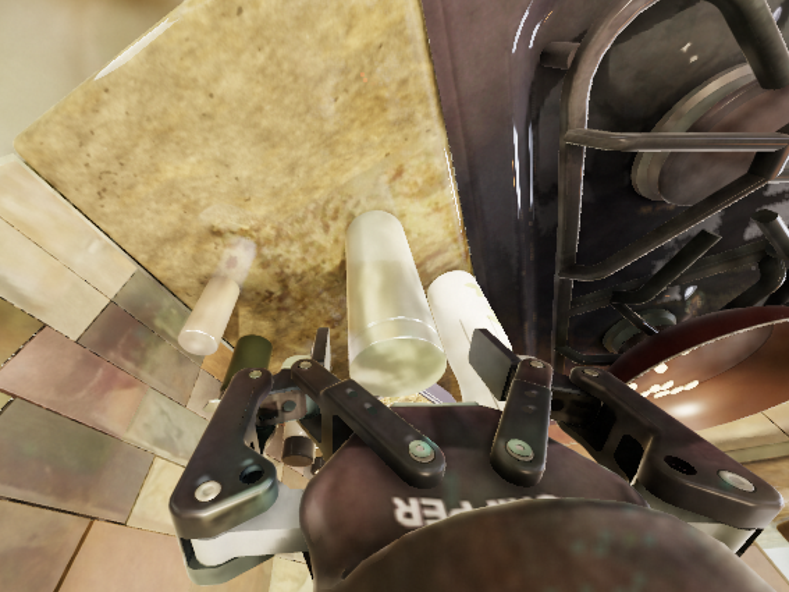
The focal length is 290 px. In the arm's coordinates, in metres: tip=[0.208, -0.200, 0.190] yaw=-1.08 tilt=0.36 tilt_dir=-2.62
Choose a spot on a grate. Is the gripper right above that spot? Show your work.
Grate: at (772, 74)
Where the gripper would land: (377, 231)
Gap right in the picture ≈ 0.191 m
Gap up in the picture ≈ 0.118 m
Picture right, in the arm's axes = (cos(yaw), sin(yaw)) = (cos(-1.08), sin(-1.08)) = (0.471, -0.882)
Picture up, in the arm's axes = (-sin(yaw), cos(yaw)) = (0.882, 0.471)
Move = gap right · picture right + gap up · picture up = 0.191 · (0.471, -0.882) + 0.118 · (0.882, 0.471) = (0.194, -0.113) m
New position = tip + move = (0.208, -0.200) + (0.194, -0.113) = (0.402, -0.313) m
Length of the move = √(0.194² + (-0.113)²) = 0.225 m
Lined up (within 0.02 m)? 0.225 ≥ 0.02, so no
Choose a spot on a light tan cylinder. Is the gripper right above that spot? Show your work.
Light tan cylinder: at (212, 315)
Where the gripper would land: (377, 231)
Gap right in the picture ≈ -0.145 m
Gap up in the picture ≈ -0.049 m
Picture right, in the arm's axes = (cos(yaw), sin(yaw)) = (cos(-1.08), sin(-1.08)) = (0.471, -0.882)
Picture up, in the arm's axes = (-sin(yaw), cos(yaw)) = (0.882, 0.471)
Move = gap right · picture right + gap up · picture up = -0.145 · (0.471, -0.882) + (-0.049) · (0.882, 0.471) = (-0.112, 0.105) m
New position = tip + move = (0.208, -0.200) + (-0.112, 0.105) = (0.096, -0.095) m
Length of the move = √((-0.112)² + 0.105²) = 0.154 m
Lined up (within 0.02 m)? 0.154 ≥ 0.02, so no
